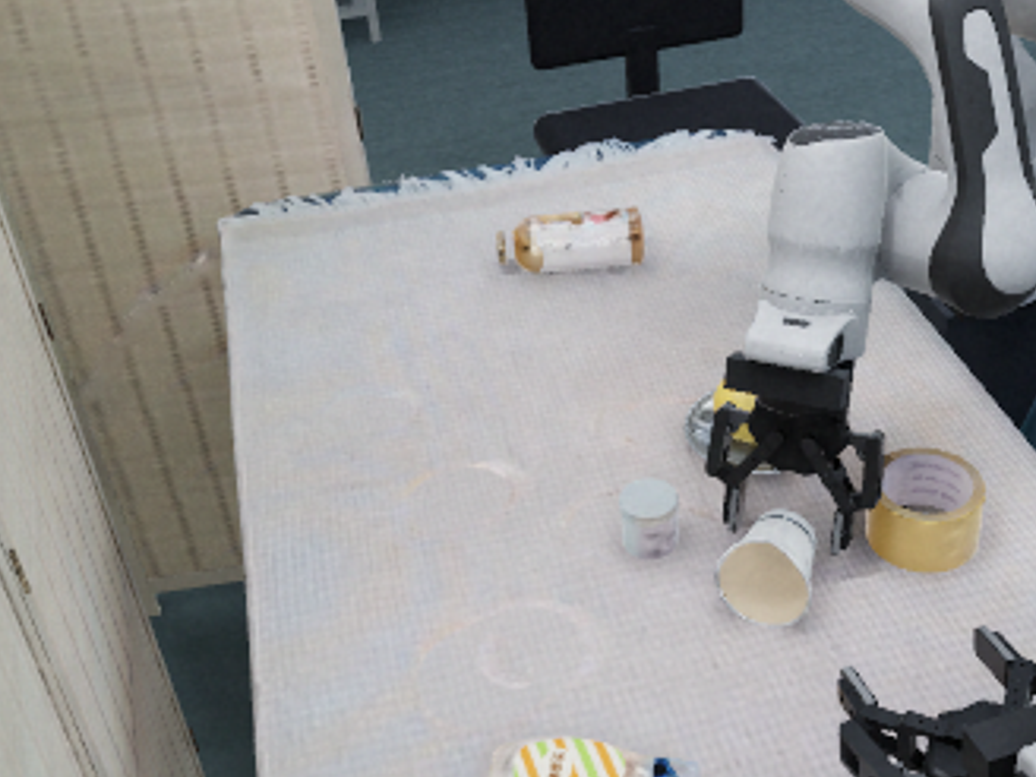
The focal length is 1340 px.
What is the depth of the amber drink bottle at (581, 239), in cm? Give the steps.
True size ~ 14.3 cm
Edges: (515, 246), (643, 234)
Apparent size = sqrt((643 - 515)**2 + (246 - 234)**2) = 129 px
Distance = focal length * true size / apparent size = 1340 * 14.3 / 129 = 148.5 cm
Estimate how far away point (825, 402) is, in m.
0.987
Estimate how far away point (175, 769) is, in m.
1.426
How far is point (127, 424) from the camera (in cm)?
195.6
